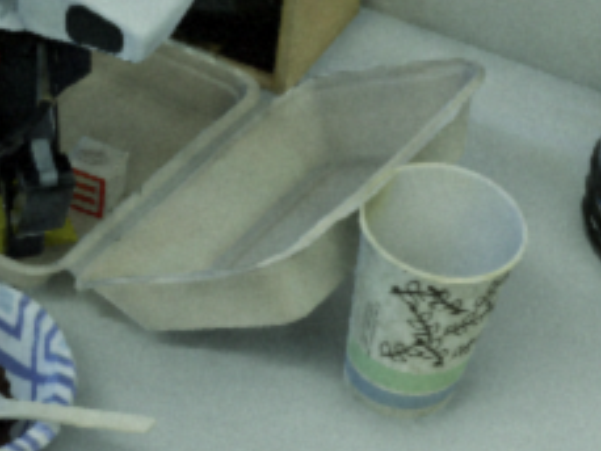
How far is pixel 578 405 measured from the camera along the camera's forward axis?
4.319 ft

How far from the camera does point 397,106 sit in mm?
1403

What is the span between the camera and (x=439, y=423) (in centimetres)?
129.4

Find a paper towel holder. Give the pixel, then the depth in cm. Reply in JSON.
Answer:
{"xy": [597, 192], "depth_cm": 140.3}

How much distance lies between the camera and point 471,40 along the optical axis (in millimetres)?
1563

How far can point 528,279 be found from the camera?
139.3 cm

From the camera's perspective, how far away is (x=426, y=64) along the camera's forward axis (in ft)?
4.552

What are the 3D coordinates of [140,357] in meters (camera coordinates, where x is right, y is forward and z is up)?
(-0.086, 1.307, -0.072)

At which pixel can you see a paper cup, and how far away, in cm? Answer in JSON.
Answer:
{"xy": [468, 253], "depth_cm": 129.3}

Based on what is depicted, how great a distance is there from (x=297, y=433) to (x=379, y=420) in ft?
0.151

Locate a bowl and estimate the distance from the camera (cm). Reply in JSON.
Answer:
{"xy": [30, 336], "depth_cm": 127.2}

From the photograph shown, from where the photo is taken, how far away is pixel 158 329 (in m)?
1.298

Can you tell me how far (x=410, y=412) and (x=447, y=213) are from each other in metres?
0.108

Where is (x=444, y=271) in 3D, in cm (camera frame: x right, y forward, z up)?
(7.8, 130.7, -2.5)

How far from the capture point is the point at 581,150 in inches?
58.72

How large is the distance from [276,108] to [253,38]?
0.096 m

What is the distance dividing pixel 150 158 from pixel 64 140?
0.175 ft
